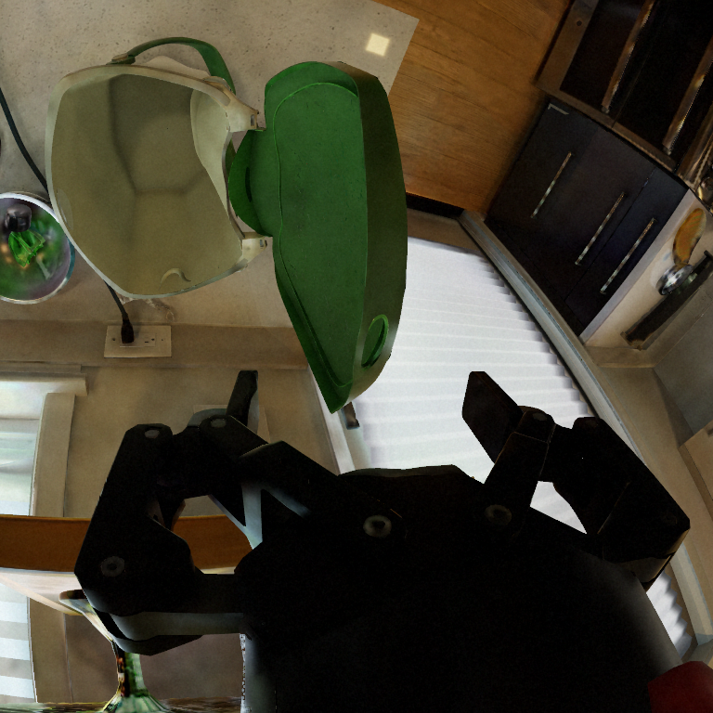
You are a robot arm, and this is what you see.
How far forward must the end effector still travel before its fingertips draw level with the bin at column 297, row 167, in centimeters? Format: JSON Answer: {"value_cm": 18.6}
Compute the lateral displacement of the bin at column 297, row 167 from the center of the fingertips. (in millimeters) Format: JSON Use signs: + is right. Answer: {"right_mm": -25}
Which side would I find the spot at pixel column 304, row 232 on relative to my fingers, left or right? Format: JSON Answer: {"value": "left"}
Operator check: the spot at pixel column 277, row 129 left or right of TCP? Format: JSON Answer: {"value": "left"}
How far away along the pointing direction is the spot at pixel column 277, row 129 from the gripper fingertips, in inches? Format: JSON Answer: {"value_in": 7.6}
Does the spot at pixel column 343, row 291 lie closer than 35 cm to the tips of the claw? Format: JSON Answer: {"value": true}
